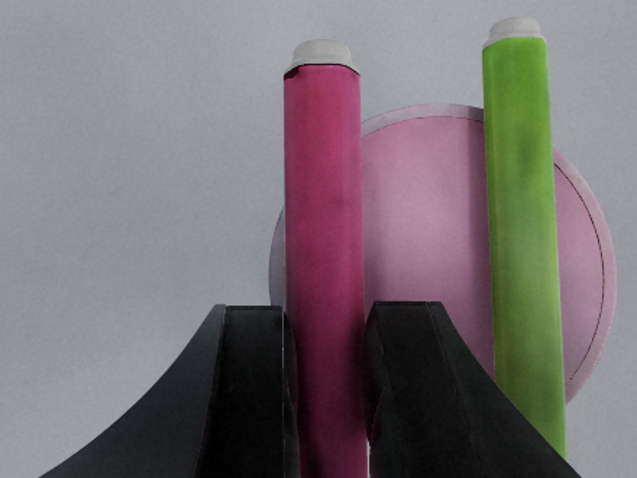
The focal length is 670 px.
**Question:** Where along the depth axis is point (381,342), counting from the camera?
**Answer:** 4.2 inches.

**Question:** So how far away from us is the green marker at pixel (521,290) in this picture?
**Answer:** 5.4 inches.

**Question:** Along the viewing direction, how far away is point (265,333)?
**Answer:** 4.3 inches.

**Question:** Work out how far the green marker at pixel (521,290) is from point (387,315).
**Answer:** 1.5 inches.

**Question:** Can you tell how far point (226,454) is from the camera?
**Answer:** 3.3 inches.

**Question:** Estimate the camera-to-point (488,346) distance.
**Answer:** 5.9 inches.

